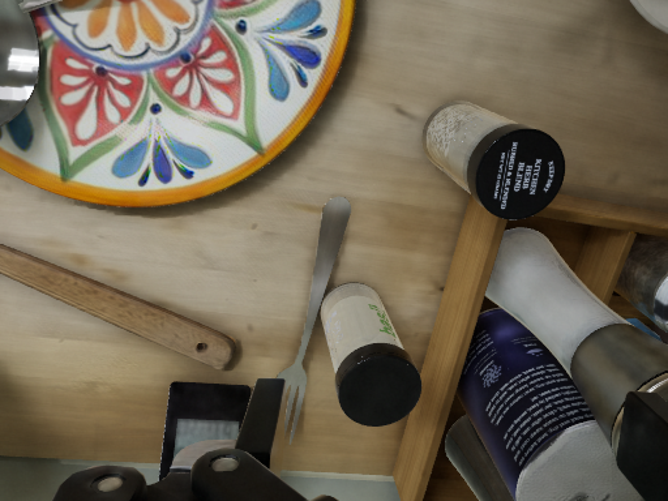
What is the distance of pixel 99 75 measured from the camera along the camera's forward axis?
0.364m

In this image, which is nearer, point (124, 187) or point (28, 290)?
point (124, 187)

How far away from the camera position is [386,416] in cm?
36.4

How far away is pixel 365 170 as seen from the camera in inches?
16.37

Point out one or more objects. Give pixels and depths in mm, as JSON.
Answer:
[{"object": "spice bottle", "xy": [362, 307], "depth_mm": 407}, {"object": "metal utensil", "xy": [338, 204], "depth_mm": 419}, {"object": "wooden spoon", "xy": [171, 332], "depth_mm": 429}]

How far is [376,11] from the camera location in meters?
0.378

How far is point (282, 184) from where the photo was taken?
0.411m

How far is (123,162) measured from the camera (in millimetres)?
376

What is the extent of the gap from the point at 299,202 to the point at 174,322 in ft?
0.401

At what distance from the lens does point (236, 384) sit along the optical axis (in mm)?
465

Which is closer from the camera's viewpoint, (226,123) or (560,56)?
(226,123)

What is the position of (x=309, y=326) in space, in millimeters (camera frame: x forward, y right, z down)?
(440, -17, 55)

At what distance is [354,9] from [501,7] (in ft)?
0.328

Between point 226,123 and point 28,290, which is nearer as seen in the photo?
point 226,123

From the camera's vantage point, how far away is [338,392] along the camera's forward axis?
0.353 m

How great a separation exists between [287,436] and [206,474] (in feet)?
1.321

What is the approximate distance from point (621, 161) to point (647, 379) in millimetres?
220

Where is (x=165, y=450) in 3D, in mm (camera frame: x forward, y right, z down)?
(419, -117, 138)
